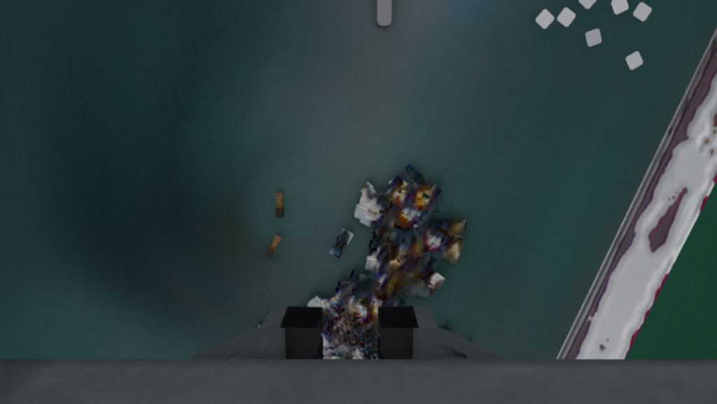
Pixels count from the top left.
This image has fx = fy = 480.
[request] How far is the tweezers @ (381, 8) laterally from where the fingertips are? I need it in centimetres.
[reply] 1.7 centimetres to the right
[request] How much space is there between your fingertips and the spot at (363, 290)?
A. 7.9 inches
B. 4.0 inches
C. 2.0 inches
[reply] A. 7.9 inches
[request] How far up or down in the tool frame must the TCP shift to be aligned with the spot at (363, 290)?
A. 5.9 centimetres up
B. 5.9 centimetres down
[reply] B. 5.9 centimetres down
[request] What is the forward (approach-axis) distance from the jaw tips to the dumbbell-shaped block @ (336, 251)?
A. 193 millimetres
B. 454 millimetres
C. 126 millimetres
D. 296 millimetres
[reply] A. 193 millimetres
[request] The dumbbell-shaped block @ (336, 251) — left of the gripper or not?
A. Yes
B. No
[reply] A. Yes
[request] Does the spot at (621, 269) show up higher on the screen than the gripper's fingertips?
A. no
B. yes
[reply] B. yes
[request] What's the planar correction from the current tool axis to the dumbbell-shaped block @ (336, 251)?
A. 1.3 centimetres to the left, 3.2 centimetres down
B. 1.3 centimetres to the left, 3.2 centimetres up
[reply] A. 1.3 centimetres to the left, 3.2 centimetres down
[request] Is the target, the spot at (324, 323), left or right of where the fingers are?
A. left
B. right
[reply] A. left
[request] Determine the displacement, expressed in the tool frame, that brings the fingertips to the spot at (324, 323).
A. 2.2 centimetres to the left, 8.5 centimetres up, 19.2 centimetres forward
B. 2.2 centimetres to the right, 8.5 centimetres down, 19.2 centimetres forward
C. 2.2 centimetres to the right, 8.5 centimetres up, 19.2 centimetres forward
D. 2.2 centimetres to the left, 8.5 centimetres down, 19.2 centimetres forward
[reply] D. 2.2 centimetres to the left, 8.5 centimetres down, 19.2 centimetres forward
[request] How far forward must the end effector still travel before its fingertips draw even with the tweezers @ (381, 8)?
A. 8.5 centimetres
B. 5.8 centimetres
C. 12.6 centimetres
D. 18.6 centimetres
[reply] D. 18.6 centimetres
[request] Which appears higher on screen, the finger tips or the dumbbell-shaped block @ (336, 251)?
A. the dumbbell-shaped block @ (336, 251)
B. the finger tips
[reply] A. the dumbbell-shaped block @ (336, 251)
